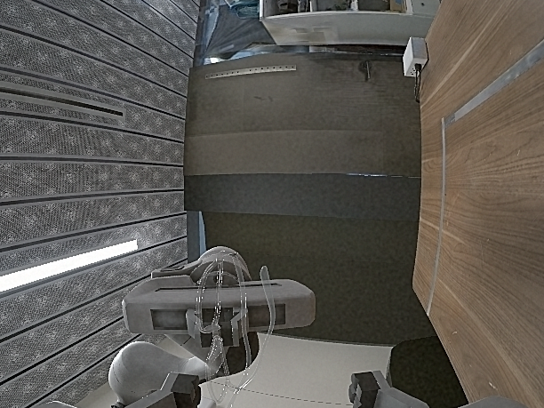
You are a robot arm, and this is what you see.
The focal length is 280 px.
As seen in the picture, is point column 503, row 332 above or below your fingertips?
Point column 503, row 332 appears above the fingertips in the picture.
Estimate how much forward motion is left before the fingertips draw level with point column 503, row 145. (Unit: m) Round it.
To be level with point column 503, row 145, the gripper must still advance 0.18 m.
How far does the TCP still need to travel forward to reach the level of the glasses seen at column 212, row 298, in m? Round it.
Along the gripper's pointing direction, the glasses seen at column 212, row 298 lies ahead of the fingertips by 0.09 m.
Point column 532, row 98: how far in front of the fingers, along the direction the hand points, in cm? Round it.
The approach-axis offset between the TCP and point column 532, row 98 is 10 cm.
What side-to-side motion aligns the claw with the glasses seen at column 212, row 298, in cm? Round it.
Measured left/right from the fingertips, the glasses seen at column 212, row 298 sits 5 cm left.
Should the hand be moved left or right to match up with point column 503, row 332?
Aligning the TCP with point column 503, row 332 requires a shift to the right.
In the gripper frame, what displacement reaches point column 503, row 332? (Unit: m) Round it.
The hand-frame displacement from the fingertips to point column 503, row 332 is 0.30 m right, 0.07 m down and 0.11 m forward.
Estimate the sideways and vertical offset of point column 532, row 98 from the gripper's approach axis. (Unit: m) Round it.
In the gripper's frame, pointing the fingers straight at point column 532, row 98 calls for a shift of 0.30 m right and 0.21 m up.
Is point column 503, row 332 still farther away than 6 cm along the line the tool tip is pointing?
yes
